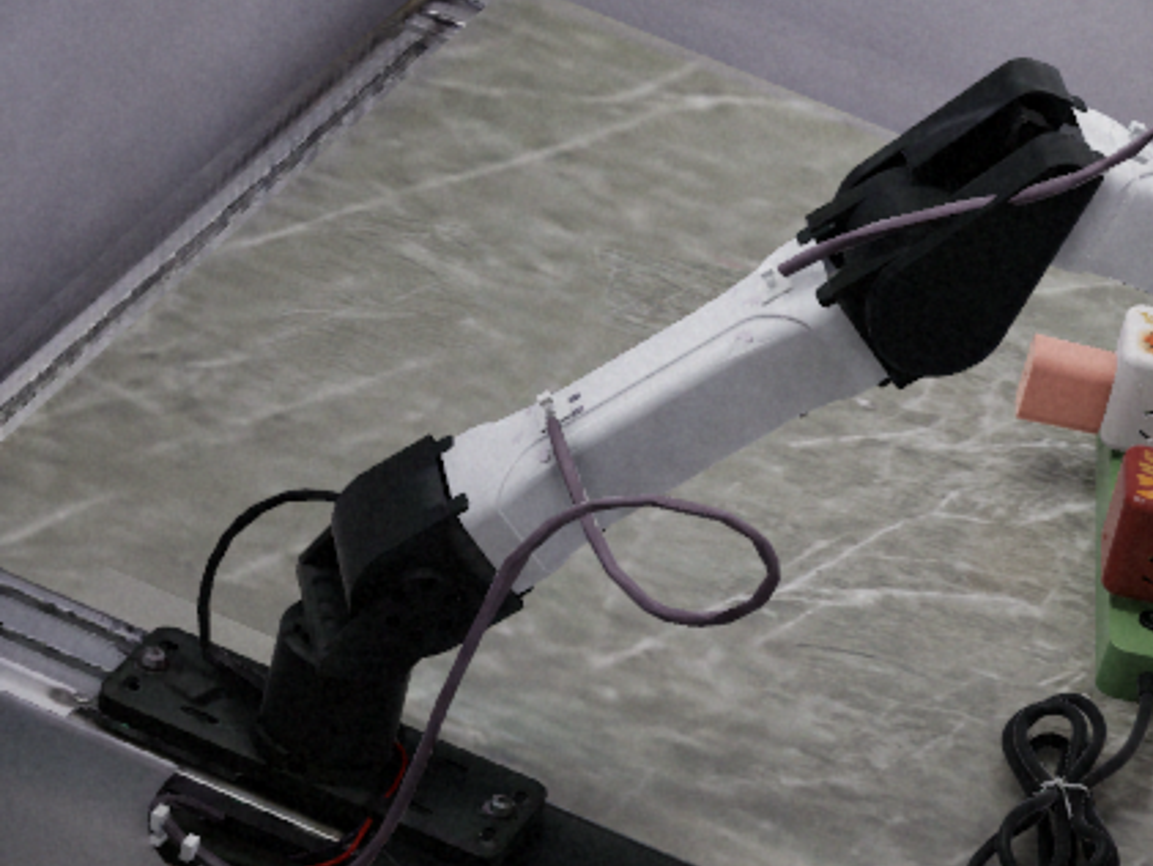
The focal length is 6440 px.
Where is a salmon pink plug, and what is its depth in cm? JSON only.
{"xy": [1066, 374], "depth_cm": 325.0}
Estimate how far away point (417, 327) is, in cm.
326.6
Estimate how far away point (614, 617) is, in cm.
308.7
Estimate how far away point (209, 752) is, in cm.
289.0
